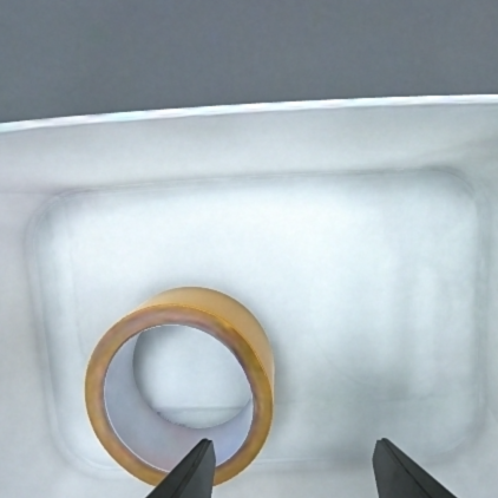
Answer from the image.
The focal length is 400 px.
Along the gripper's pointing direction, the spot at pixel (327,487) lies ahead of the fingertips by 2.0in.
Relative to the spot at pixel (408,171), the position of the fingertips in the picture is lower.
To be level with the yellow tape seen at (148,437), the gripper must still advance 2.4in.
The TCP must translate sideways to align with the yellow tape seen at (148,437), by 3.0in to the left.
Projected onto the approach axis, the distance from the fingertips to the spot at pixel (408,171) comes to 5.8in.
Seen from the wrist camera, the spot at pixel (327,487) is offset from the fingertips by 0.9in to the right.
